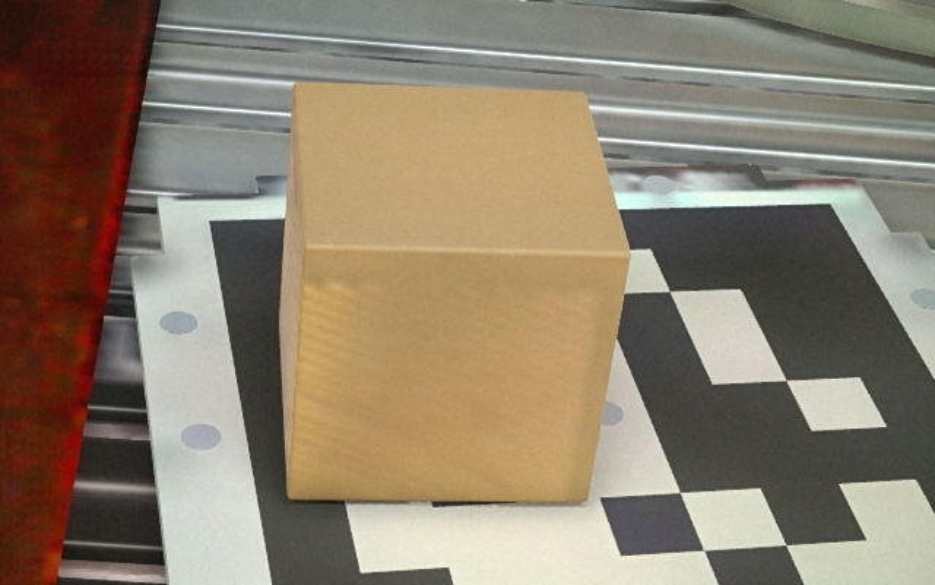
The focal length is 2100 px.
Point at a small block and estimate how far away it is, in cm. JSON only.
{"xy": [440, 201], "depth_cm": 38.1}
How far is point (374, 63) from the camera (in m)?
0.551
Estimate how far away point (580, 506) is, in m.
0.409
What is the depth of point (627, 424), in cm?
43.2
